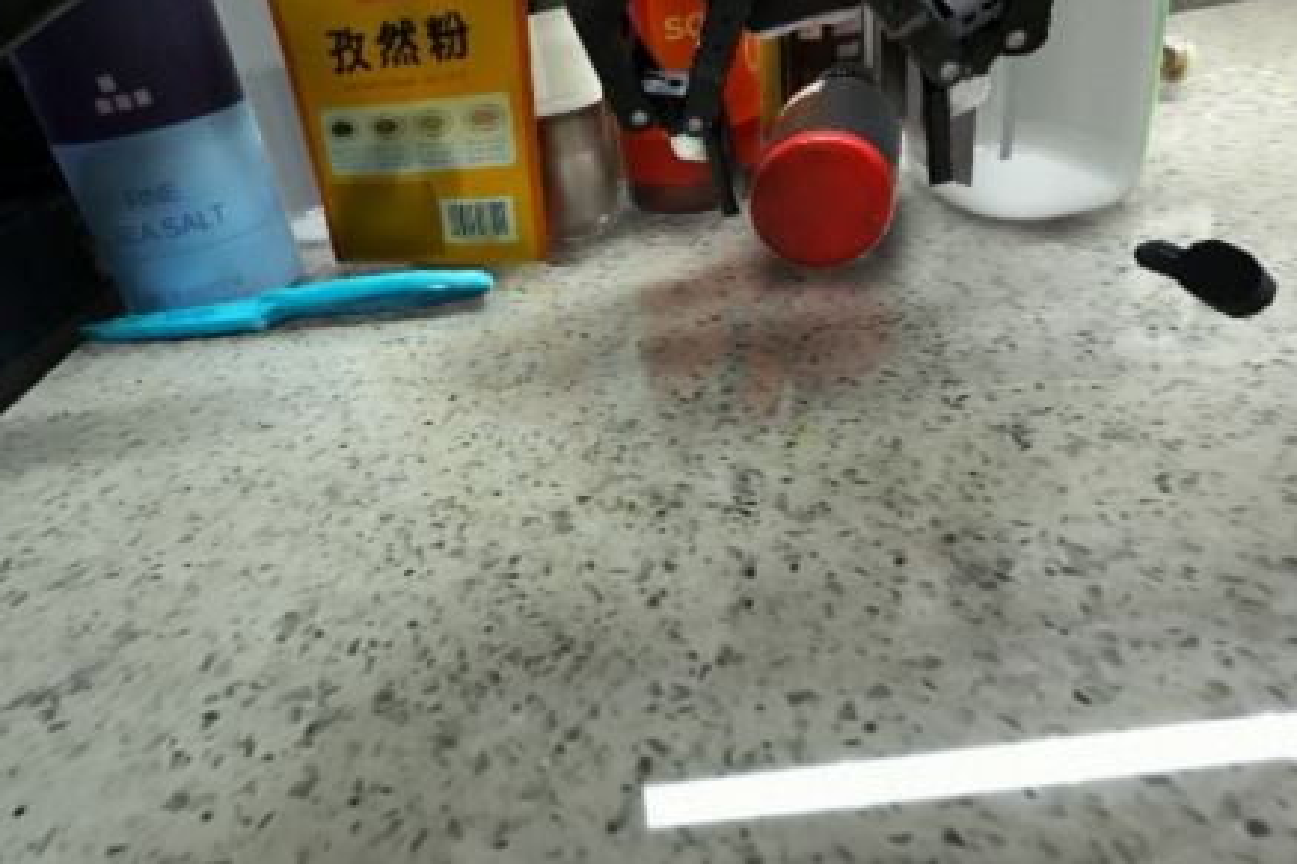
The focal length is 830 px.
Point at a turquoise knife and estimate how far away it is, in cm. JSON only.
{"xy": [411, 289], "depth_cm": 32.6}
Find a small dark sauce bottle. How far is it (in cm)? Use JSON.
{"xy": [850, 194], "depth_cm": 28.2}
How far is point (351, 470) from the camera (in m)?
0.238
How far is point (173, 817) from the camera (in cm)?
14.7
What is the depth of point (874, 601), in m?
0.162
